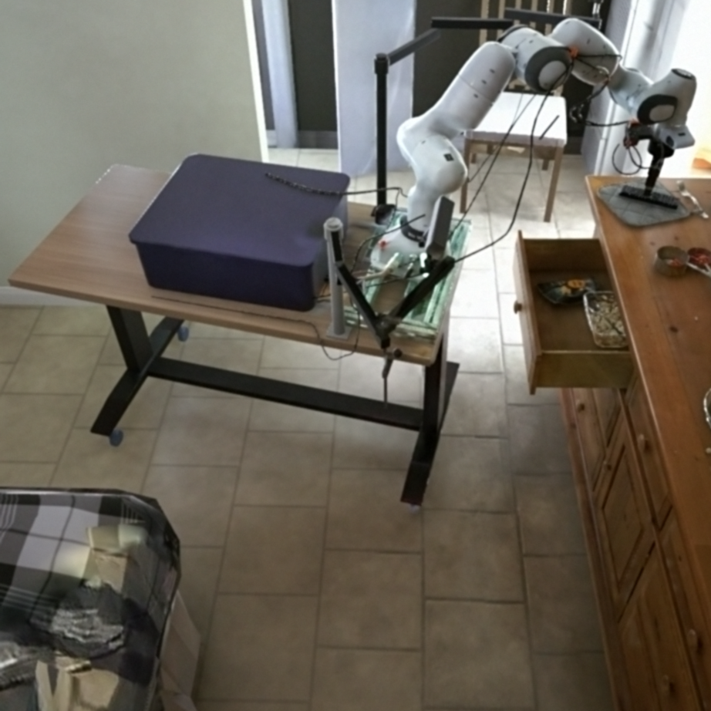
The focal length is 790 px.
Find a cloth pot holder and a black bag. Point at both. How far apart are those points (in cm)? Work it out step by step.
Cloth pot holder: pixel (650, 214), depth ≈ 224.9 cm
Black bag: pixel (563, 293), depth ≈ 233.3 cm
Offset across the image ≈ 31.8 cm
Depth offset = 233.3 - 224.9 = 8.4 cm
Distance = sqrt(offset across the image^2 + depth offset^2) = sqrt(31.8^2 + 8.4^2) = 32.9 cm
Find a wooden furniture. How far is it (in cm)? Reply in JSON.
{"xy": [588, 419], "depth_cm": 250.0}
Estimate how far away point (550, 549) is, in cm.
247.2
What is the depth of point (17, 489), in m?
2.051
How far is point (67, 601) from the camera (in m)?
1.666
